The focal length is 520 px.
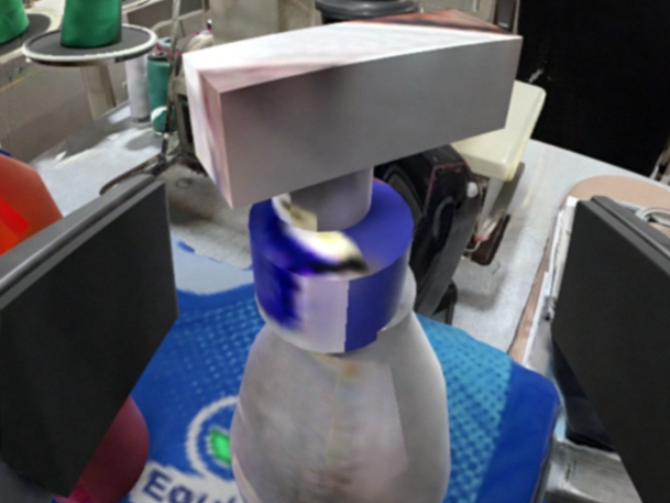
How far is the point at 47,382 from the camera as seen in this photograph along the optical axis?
0.05 m

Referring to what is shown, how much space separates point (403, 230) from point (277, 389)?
4.5cm

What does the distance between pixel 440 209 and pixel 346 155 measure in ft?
0.83

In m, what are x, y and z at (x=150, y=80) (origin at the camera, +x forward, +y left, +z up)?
(0.612, 0.237, 0.220)

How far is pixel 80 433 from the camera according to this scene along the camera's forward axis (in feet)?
0.20

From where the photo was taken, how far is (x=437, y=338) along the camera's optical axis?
12.40 inches

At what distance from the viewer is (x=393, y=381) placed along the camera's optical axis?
0.10 meters

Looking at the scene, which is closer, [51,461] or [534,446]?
[51,461]

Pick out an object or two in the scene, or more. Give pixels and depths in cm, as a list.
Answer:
- white spray bottle [318, 225]: 8.4 cm
- cream thread stand [144, 40]: 38.5 cm

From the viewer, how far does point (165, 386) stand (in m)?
0.28

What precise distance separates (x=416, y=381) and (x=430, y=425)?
13 mm

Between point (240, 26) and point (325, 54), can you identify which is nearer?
point (325, 54)

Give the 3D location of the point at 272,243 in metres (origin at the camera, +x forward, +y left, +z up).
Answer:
(0.084, 0.010, 0.001)

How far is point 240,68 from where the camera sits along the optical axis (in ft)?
0.20

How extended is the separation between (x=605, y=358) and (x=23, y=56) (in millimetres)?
507

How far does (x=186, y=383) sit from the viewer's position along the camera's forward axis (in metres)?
0.28

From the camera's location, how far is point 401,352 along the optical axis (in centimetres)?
10.0

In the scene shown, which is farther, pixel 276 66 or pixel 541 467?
pixel 541 467
